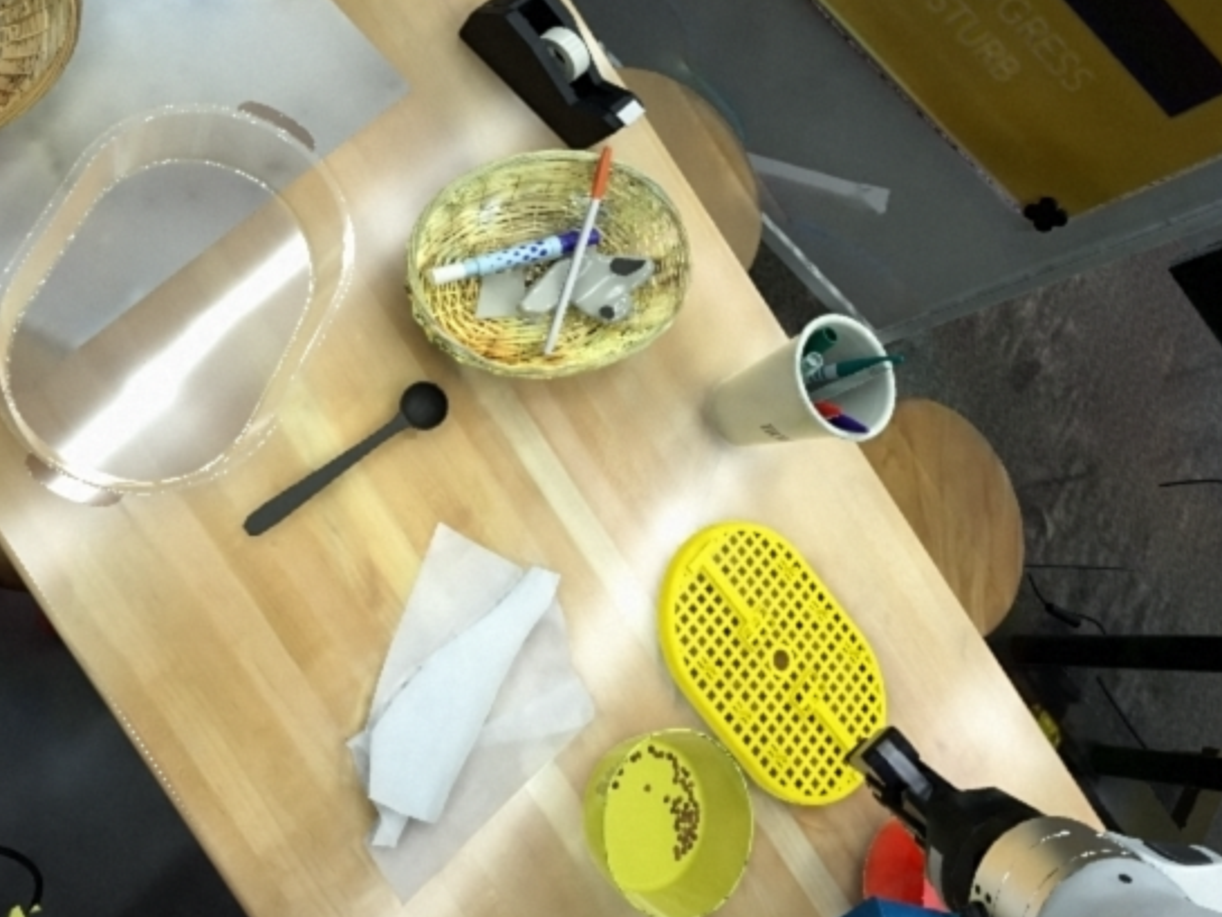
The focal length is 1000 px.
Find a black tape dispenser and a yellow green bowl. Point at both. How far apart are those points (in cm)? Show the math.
Black tape dispenser: pixel (510, 39), depth ≈ 77.6 cm
Yellow green bowl: pixel (714, 871), depth ≈ 68.7 cm
Gap across the image ≈ 61.8 cm
Depth gap = 77.6 - 68.7 = 8.9 cm
Straight-line distance = √(gap across the image² + depth gap²) = √(61.8² + 8.9²) = 62.4 cm
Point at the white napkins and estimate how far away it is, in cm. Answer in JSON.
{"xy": [474, 705], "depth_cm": 66.2}
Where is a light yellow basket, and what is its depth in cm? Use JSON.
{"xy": [537, 173], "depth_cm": 76.0}
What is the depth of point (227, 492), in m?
0.644
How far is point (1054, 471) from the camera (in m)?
2.339
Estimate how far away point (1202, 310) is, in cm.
146.6
